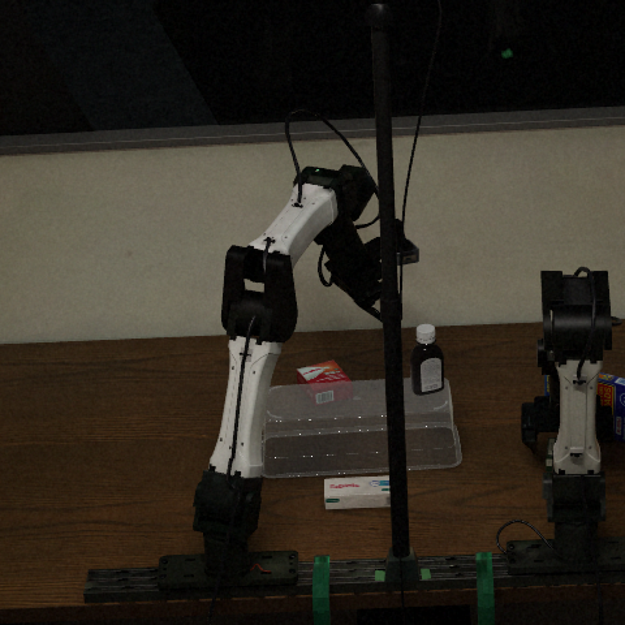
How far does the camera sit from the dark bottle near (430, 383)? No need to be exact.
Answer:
It's roughly 3.2 m from the lens.
